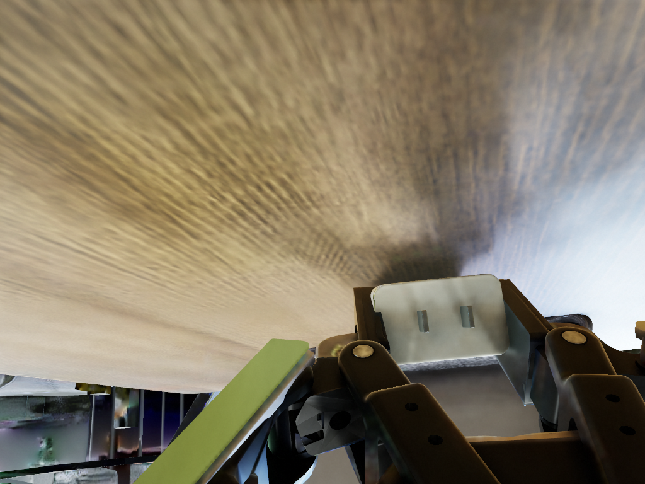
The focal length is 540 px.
What's the depth of the white charger @ (x=461, y=324) in this frame? Give it in centimeters. -> 15.1 centimeters
Is distance camera to the point at (x=395, y=61) smaller than 5 centimeters? Return a boolean. -> false
What is the distance between the camera and the point at (x=359, y=27)? Give it in centimeters. -> 7.3 centimeters
depth check: the point at (x=361, y=360) beyond the point at (x=443, y=74)? Return a boolean. -> true
What's the extra depth of the point at (x=249, y=222) beyond the point at (x=276, y=71)? Give it in centimeters. -> 5.4 centimeters
Tell me how far into the scene the point at (x=484, y=21) sits, measured from the camera. Give it in centimeters. -> 7.3 centimeters
Compute the norm of the vector from the point at (x=359, y=27) to the white charger @ (x=461, y=324). Give it in centimeters. -> 10.0 centimeters
